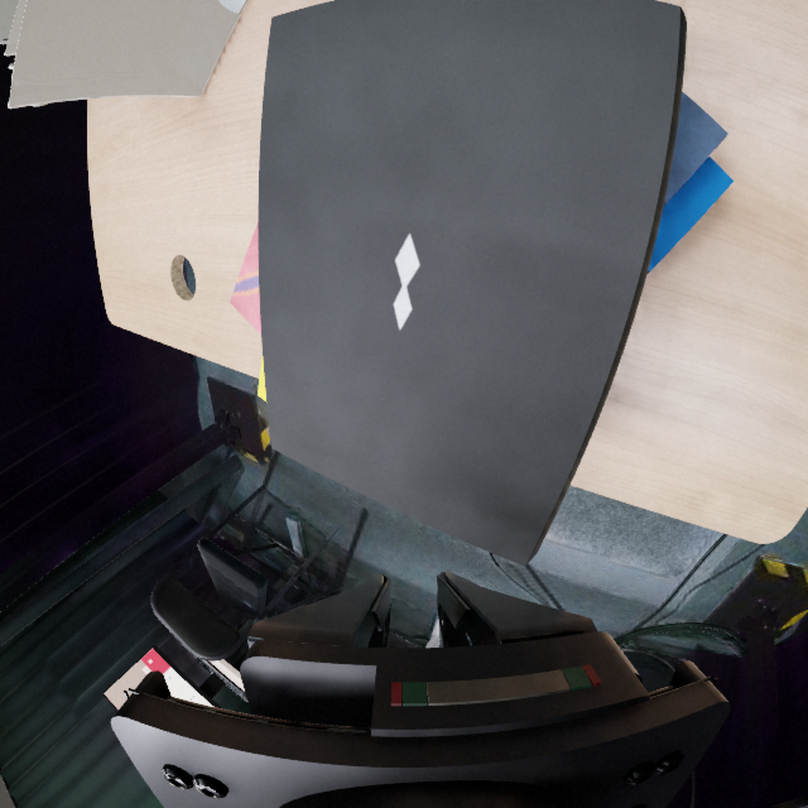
Should the TCP slide left or right to align with the surface at (437, 510)?
(A) left (B) right
B

need to line the fingers up with the surface at (171, 312), which way, left or right?
(A) right (B) left
B

how far do the fingers have to go forward to get to the surface at (398, 437)
(A) 32 mm (B) 48 mm
A

Distance the end effector must still advance to draw even with the surface at (171, 312)?
(A) 156 mm (B) 262 mm
B

how far is the surface at (398, 437) off the gripper centerline, left or right in mm?
Left by 6 mm.

How far above or below the gripper's pointing line does the surface at (437, 510) sit in the in-hand camera in mm?
Up by 19 mm.

